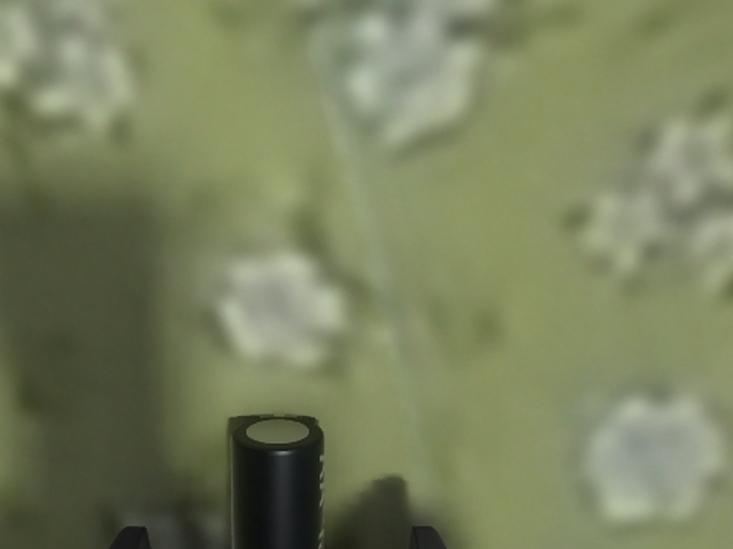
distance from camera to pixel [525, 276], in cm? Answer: The camera sees pixel [525, 276] at a depth of 13.3 cm.
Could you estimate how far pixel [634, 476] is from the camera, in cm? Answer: Looking through the camera, pixel [634, 476] is about 14.0 cm away.
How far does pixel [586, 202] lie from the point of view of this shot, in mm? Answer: Pixel [586, 202] is at a depth of 131 mm.
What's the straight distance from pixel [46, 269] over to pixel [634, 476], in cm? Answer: Measured in 3D, the distance from pixel [46, 269] to pixel [634, 476] is 9.6 cm.
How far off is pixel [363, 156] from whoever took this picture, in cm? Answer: The camera is separated from pixel [363, 156] by 12.7 cm.
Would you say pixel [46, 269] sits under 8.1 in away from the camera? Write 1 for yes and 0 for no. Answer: 1
